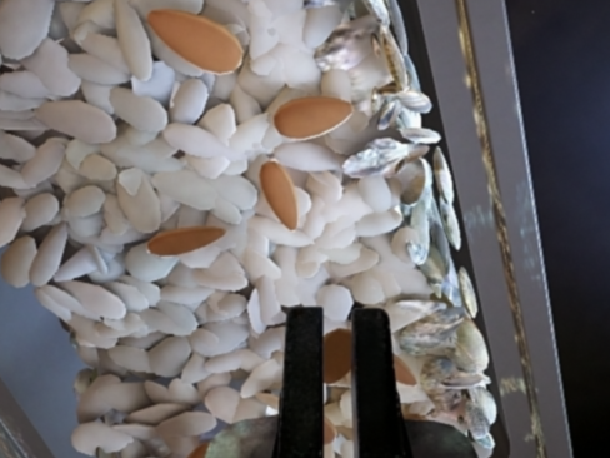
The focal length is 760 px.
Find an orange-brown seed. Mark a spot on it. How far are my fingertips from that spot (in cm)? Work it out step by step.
Where the fingertips would meet: at (338, 342), depth ≈ 15.4 cm
Orange-brown seed: at (179, 29), depth ≈ 13.6 cm
Forward = object depth - fingertip depth = 13.6 - 15.4 = -1.8 cm
Right of the fingertips ≈ -2.9 cm
Down from the fingertips ≈ -6.0 cm
Distance = sqrt(forward^2 + right^2 + down^2) = sqrt((-1.8)^2 + (-2.9)^2 + (-6.0)^2) = 6.9 cm
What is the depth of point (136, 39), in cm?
14.2
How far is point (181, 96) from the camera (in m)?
0.149
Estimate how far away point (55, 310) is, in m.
0.186
